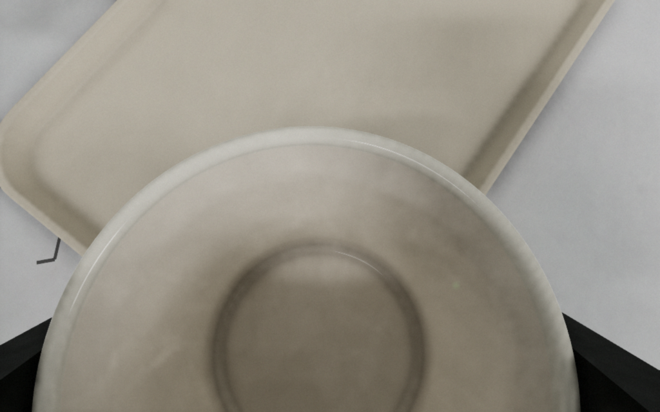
* **the surface at (185, 22) observed depth:** 18.6 centimetres
* **camera depth of the surface at (626, 77):** 18.0 centimetres
* **the surface at (651, 312) vs the surface at (96, 248) depth delta:** 9.5 centimetres
* **camera-to-surface at (424, 362) distance:** 11.6 centimetres
